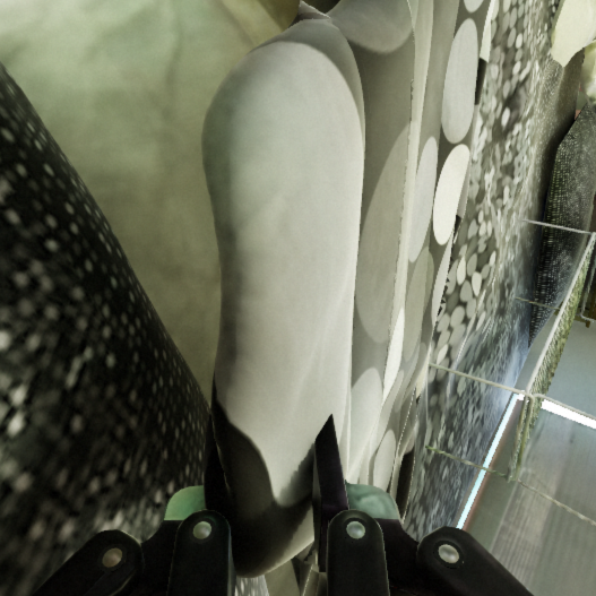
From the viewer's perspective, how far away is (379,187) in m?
0.180

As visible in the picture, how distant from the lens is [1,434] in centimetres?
12.4

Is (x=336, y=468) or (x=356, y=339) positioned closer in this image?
(x=336, y=468)

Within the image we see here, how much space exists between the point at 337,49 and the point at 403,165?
9.4cm

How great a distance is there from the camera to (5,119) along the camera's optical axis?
0.155 m

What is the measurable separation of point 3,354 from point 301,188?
0.312ft

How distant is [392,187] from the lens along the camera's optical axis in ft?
0.659

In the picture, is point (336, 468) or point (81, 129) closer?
point (336, 468)

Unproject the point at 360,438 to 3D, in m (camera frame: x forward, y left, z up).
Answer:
(0.231, -0.029, -0.064)

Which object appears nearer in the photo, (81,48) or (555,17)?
(81,48)

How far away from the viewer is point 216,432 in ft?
0.347

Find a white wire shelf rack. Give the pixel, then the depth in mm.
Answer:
(537, 402), 921 mm

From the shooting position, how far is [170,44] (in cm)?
30.6

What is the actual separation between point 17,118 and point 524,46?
0.840 meters

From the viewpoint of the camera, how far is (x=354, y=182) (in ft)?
0.416

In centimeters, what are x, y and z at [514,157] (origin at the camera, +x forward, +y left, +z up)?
(90.8, -41.6, 27.3)

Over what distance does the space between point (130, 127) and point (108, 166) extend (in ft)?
0.100

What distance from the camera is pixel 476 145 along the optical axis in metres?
0.732
